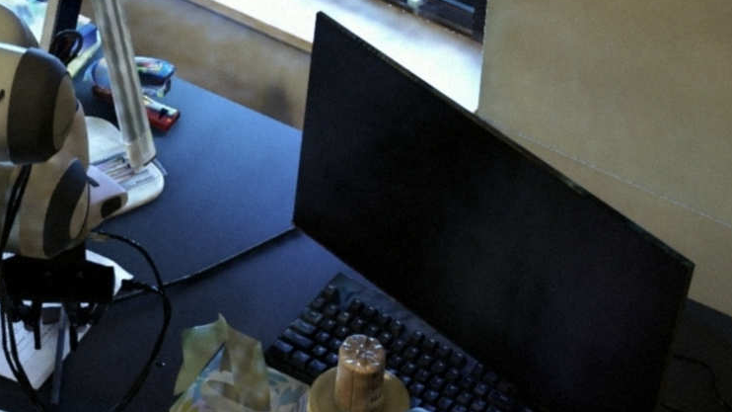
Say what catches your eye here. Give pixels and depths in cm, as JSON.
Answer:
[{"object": "black monitor", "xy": [522, 247], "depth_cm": 280.9}, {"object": "wrapped bandage roll", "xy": [359, 366], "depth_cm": 266.9}]

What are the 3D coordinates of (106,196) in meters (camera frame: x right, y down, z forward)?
(-0.284, -0.011, 2.883)

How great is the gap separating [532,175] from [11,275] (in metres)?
0.568

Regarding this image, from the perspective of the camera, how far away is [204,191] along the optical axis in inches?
128.91

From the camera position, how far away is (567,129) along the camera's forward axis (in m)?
3.276

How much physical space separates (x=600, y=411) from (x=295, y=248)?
531mm

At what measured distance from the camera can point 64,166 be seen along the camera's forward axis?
2749 millimetres

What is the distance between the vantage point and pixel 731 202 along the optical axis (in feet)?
10.478

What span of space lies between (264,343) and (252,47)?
56.5cm

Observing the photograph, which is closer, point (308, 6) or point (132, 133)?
point (132, 133)

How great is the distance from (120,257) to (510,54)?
0.540 m

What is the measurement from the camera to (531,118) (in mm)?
3299

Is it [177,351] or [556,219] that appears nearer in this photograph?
[556,219]

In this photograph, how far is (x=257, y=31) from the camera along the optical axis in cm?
348.4

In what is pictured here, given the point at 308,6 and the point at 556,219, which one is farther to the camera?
the point at 308,6

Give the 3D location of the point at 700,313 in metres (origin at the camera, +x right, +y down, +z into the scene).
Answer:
(0.402, 0.129, 3.155)

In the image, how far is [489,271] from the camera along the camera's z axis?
9.402ft

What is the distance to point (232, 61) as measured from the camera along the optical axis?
3.547 meters
